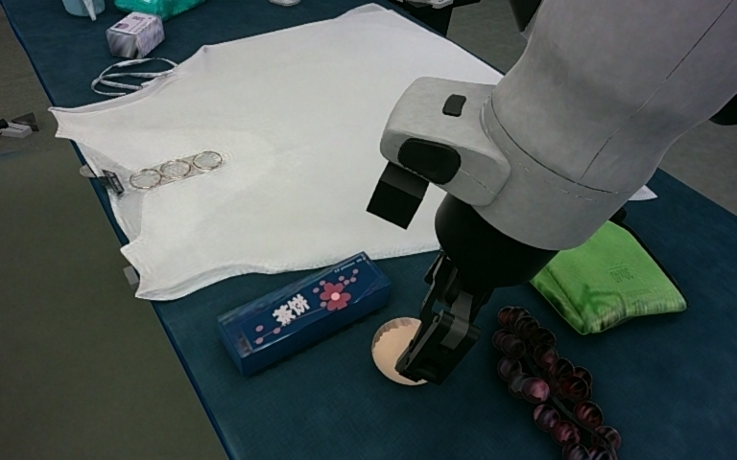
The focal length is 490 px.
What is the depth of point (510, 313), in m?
0.47
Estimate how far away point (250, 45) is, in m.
0.84
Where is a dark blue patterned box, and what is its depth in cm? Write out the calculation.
Pixel: (301, 313)
Edge pixels: (226, 349), (381, 271)
Size in the image = √((381 - 226)² + (349 - 271)²) = 174 px
Physical size ≈ 16.0 cm
Depth = focal length × physical size / size in the image = 490 × 16.0 / 174 = 45.1 cm
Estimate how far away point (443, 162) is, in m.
0.25
